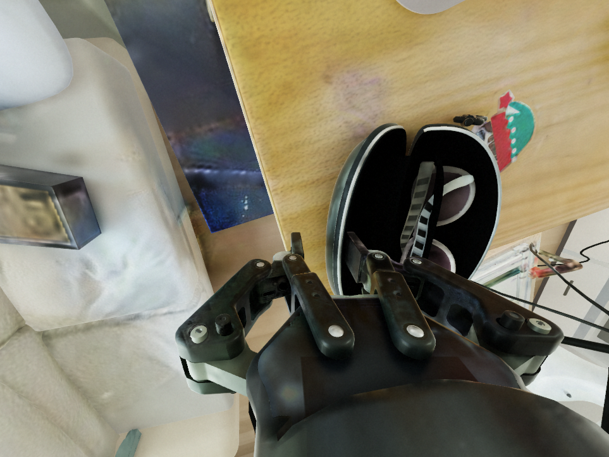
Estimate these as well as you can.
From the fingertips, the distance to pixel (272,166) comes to 7 centimetres.
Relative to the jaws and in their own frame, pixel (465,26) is 10 centimetres right, 15 centimetres up and 5 centimetres forward.
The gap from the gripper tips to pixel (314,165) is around 6 centimetres.
